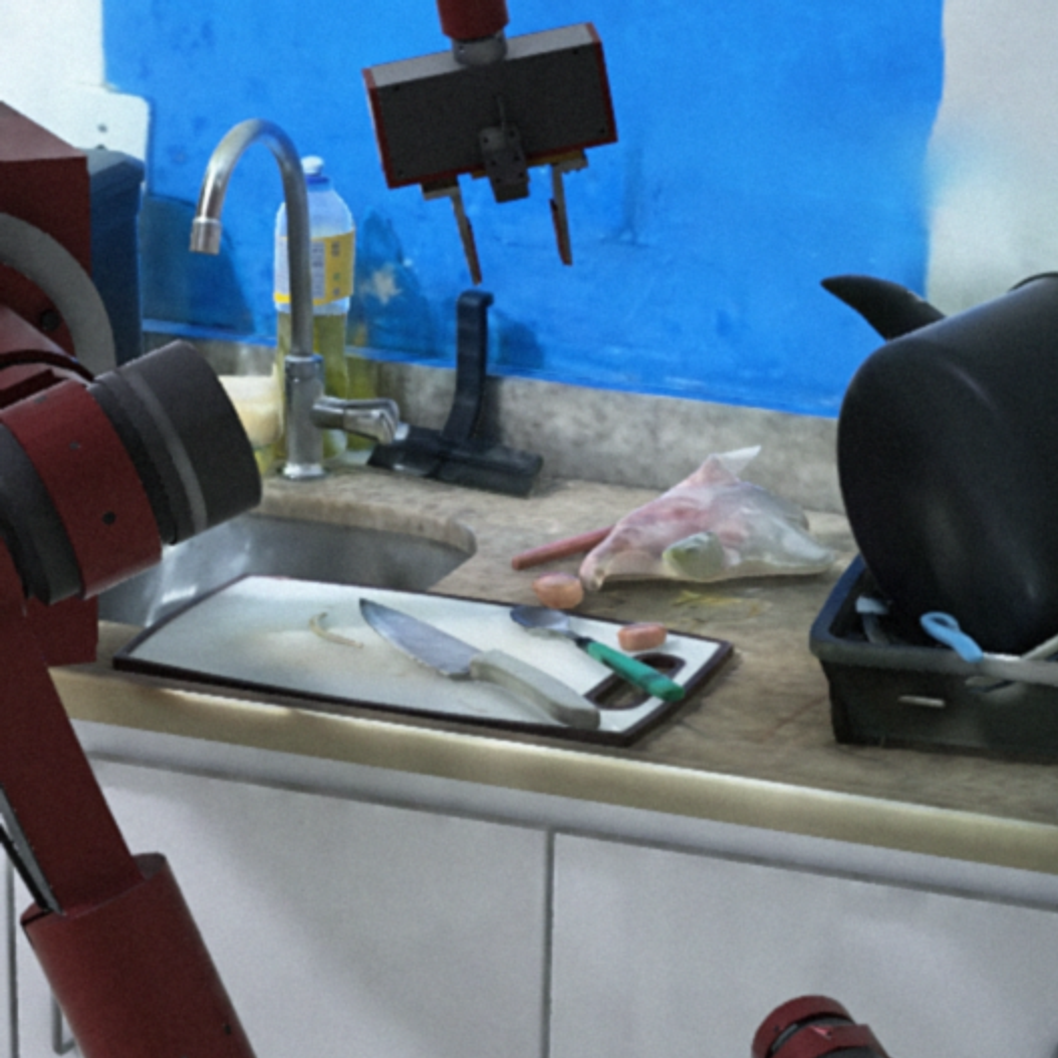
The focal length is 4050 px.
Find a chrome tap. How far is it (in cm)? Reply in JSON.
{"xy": [310, 464], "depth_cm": 312.6}
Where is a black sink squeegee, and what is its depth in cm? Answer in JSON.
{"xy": [436, 462], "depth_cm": 313.7}
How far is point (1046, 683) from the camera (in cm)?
254.8
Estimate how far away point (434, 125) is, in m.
2.716
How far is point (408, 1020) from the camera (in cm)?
269.7
